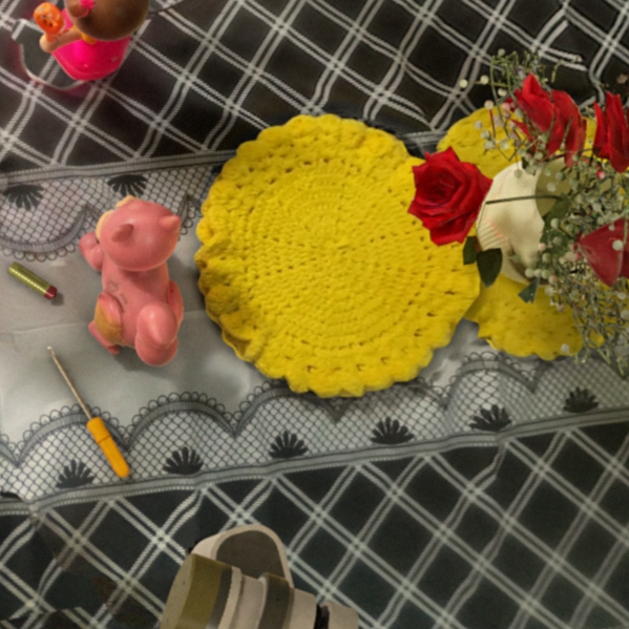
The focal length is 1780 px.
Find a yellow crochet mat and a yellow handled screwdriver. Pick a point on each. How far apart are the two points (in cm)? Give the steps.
Yellow crochet mat: pixel (289, 286), depth ≈ 172.2 cm
Yellow handled screwdriver: pixel (95, 424), depth ≈ 163.5 cm
Difference across the image ≈ 21.8 cm
Depth difference = 172.2 - 163.5 = 8.7 cm
Total distance = √(difference across the image² + depth difference²) = √(21.8² + 8.7²) = 23.5 cm
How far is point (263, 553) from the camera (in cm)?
111.0
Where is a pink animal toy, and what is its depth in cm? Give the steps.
Pixel: (152, 233)
Opposite edges: (129, 195), (132, 347)
Size in pixels = √((132 - 129)² + (347 - 195)²) = 152 px
Physical size ≈ 14.1 cm
Distance = focal length × physical size / size in pixels = 1780 × 14.1 / 152 = 165.1 cm
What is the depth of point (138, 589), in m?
1.620
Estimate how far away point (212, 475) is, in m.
1.665
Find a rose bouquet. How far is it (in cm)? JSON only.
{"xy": [442, 190], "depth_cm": 162.0}
